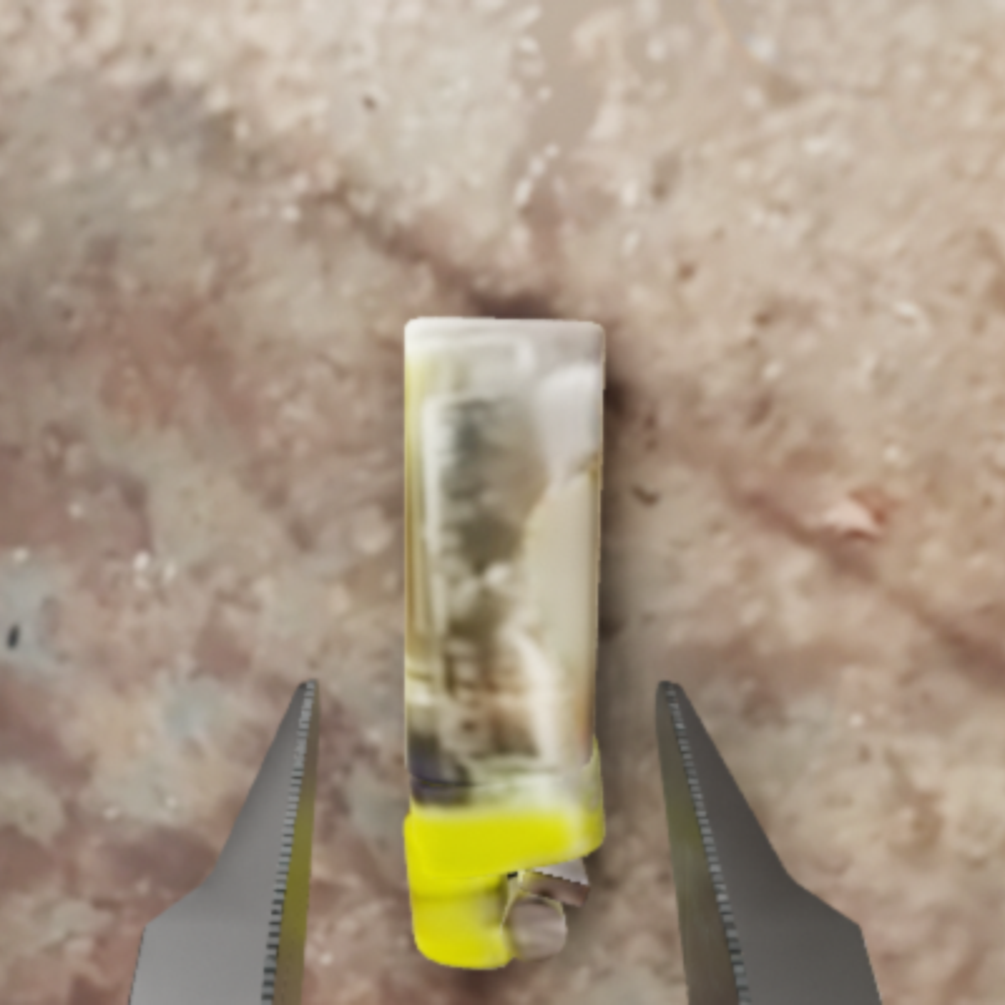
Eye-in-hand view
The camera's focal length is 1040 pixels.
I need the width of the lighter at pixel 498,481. Maybe 2.4 cm.
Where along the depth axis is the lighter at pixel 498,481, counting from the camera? The camera is 12.5 cm from the lighter at pixel 498,481.
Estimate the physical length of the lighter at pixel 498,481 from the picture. My estimate is 8.2 cm.
